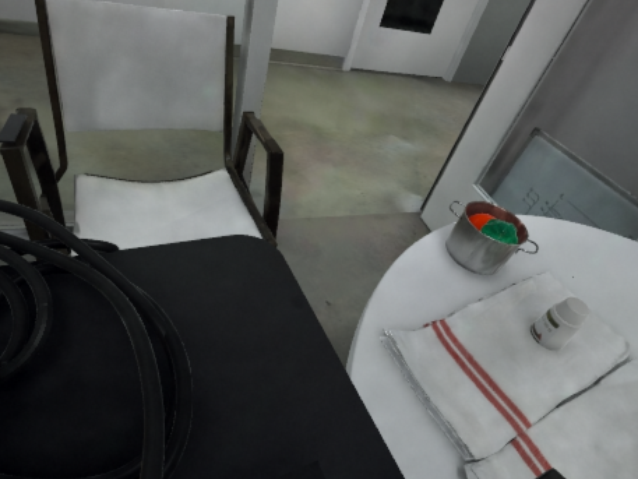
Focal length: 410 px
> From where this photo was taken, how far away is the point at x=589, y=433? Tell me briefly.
Looks like 42.7 cm.
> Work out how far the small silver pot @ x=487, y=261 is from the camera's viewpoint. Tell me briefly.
Maybe 56.9 cm.
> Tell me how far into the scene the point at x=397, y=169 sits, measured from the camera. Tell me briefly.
I'd say 221.9 cm.
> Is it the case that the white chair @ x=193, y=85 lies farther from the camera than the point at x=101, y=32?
Yes.
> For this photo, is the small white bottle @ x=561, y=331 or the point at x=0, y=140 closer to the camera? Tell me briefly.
The small white bottle @ x=561, y=331 is nearer.
